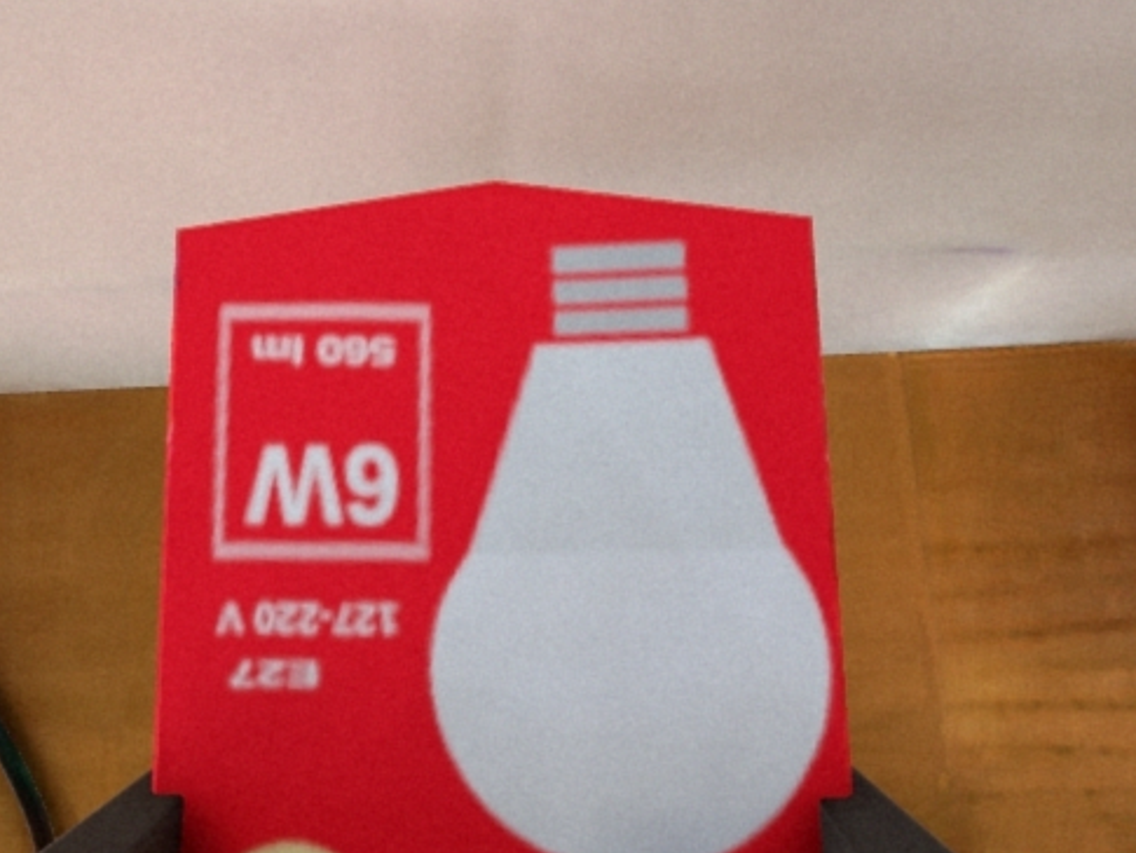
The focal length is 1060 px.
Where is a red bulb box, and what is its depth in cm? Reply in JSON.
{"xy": [579, 631], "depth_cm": 8.6}
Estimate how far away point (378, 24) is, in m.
0.120
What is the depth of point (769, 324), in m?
0.089
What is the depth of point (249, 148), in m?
0.146
